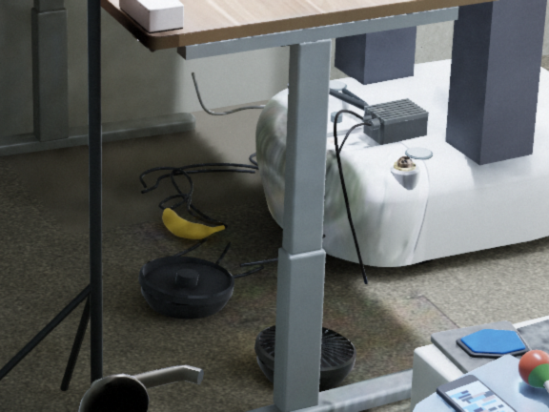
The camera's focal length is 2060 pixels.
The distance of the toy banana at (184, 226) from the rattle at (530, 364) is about 161 centimetres.
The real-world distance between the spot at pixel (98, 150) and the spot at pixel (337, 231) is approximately 99 centimetres.
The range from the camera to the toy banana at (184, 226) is 474 centimetres.
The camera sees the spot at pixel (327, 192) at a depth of 453 centimetres.
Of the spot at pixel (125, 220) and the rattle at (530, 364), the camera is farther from the spot at pixel (125, 220).
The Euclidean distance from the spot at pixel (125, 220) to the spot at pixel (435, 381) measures 132 centimetres.
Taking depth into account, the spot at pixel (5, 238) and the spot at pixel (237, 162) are 70 centimetres apart.
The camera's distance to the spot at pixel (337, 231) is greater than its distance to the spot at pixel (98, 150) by 86 centimetres.
